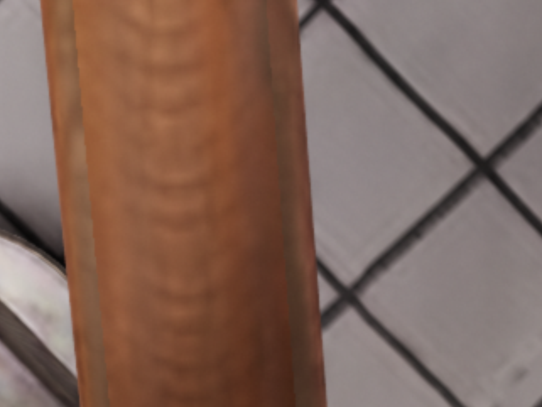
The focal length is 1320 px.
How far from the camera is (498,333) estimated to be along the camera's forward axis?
0.282 metres

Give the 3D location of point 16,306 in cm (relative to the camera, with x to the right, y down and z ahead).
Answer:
(-4.9, 2.0, 25.4)

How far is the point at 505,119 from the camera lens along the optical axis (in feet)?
0.899

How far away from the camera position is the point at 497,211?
0.908ft

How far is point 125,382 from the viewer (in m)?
0.131

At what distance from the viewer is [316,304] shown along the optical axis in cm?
14.0

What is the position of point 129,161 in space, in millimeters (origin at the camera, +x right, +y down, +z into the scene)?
(-14, -4, 127)

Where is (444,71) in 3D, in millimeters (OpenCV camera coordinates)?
(35, -27, 271)

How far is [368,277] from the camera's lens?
278 millimetres

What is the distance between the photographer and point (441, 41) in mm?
270

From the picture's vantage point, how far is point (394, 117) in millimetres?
272

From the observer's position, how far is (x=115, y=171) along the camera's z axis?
12.8 cm
